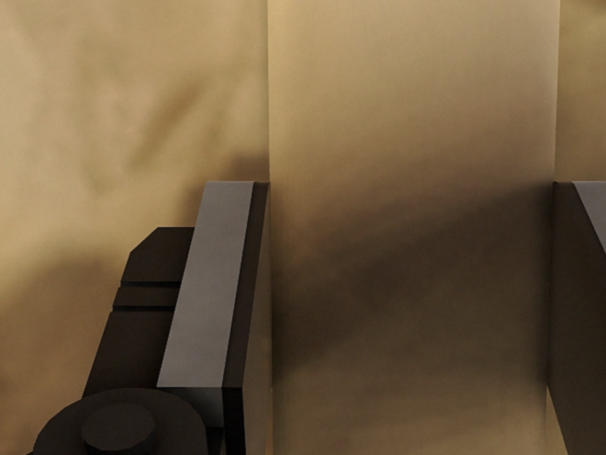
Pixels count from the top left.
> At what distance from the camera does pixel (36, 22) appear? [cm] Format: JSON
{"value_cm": 16.4}
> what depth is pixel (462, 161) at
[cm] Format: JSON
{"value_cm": 11.0}
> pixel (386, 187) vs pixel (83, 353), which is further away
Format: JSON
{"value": "pixel (83, 353)"}
